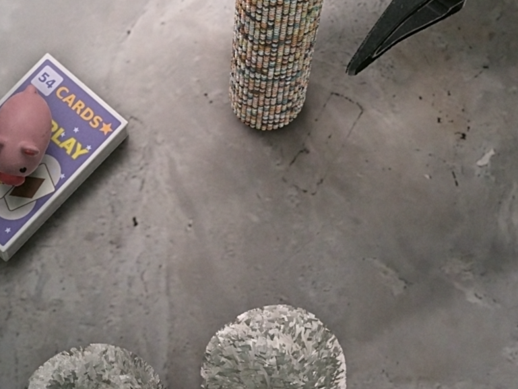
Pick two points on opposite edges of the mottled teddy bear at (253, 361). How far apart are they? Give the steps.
Actual size: about 6.5 cm
Edge pixels: (202, 361), (344, 361)
Size in the image = 344 - 202 = 142 px
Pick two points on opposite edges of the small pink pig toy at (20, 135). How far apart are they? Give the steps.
Actual size: about 4.8 cm
Edge pixels: (4, 184), (36, 88)
Size in the image = sqrt((36 - 4)^2 + (184 - 88)^2) = 101 px
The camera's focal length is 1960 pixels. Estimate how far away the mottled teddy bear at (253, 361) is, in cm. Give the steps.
Distance = focal length * actual size / size in the image = 1960 * 6.5 / 142 = 89.7 cm
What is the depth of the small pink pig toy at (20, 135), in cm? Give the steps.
Distance = focal length * actual size / size in the image = 1960 * 4.8 / 101 = 93.1 cm
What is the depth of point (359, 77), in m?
1.004
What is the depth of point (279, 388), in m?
0.870
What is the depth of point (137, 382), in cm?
88.9
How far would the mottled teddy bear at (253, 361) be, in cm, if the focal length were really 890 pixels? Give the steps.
Distance = focal length * actual size / size in the image = 890 * 6.5 / 142 = 40.7 cm
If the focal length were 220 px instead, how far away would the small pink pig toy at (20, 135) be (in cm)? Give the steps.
Distance = focal length * actual size / size in the image = 220 * 4.8 / 101 = 10.5 cm
